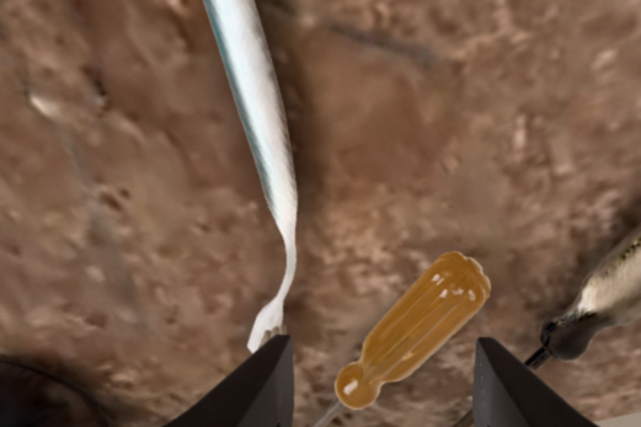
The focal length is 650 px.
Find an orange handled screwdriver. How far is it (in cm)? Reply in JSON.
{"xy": [417, 340], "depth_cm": 17.4}
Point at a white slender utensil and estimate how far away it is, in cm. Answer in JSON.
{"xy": [242, 59], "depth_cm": 13.8}
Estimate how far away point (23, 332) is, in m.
0.20
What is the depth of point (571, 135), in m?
0.16
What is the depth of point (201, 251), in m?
0.18
